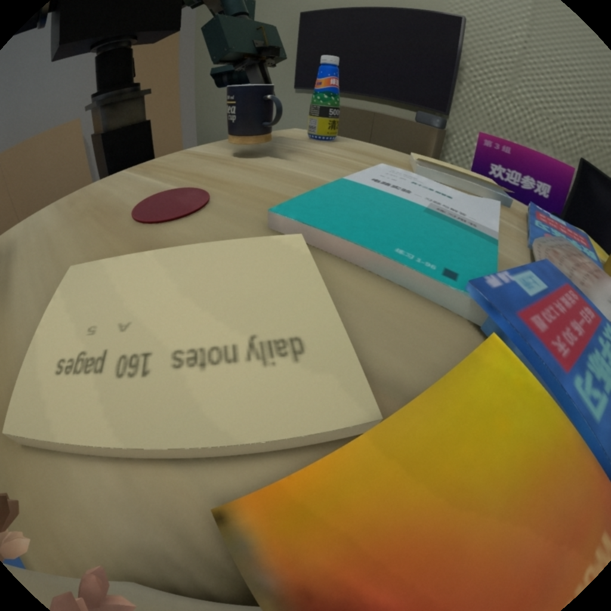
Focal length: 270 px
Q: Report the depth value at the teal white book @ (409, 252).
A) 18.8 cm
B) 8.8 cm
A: A)
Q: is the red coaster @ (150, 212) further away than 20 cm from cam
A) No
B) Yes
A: B)
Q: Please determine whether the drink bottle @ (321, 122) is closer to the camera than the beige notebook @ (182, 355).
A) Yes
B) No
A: B)
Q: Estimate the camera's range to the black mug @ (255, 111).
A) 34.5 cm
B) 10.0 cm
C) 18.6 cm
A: A)
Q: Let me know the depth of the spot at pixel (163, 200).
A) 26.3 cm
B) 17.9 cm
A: A)
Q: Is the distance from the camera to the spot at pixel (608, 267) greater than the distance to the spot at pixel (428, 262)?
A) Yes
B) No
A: A)
